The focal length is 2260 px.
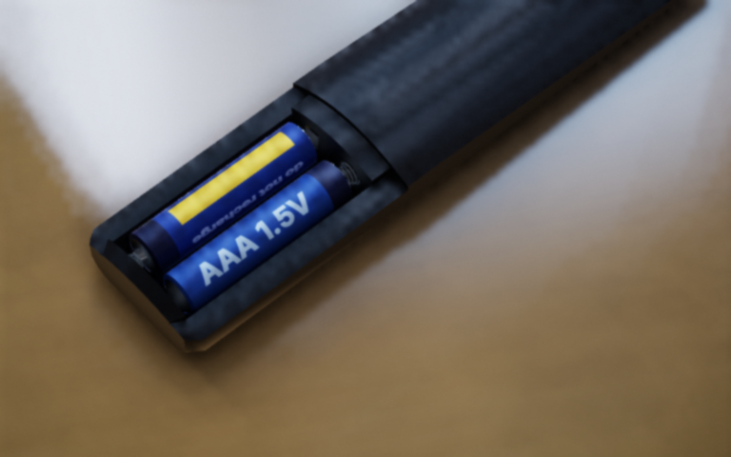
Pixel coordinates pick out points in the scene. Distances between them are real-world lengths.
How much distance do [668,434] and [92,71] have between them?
15.0 centimetres

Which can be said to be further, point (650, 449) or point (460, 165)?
point (460, 165)

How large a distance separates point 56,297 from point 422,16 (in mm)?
99

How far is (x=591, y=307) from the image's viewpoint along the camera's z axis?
1.508ft

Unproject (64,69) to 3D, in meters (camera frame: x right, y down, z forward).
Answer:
(-0.066, -0.035, 0.497)

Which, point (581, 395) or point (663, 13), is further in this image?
point (663, 13)

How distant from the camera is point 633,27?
1.611ft

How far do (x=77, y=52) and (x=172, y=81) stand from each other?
23 millimetres

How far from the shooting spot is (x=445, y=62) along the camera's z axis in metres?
0.478

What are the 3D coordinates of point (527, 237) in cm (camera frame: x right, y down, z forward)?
(3.4, 0.2, 47.0)

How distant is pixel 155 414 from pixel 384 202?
2.52 inches

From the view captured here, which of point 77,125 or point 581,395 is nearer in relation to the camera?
point 581,395

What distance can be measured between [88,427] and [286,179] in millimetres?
66

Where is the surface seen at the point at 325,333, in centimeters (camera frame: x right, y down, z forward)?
(-0.8, 2.1, 45.7)

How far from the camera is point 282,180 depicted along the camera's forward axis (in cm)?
46.8

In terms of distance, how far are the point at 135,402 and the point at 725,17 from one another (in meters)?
0.159

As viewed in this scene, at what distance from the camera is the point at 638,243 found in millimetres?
468

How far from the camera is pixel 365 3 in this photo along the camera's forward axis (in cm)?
50.6

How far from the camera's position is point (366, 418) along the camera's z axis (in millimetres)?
446

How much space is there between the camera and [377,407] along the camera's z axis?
0.447 meters

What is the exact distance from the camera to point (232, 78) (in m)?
0.495
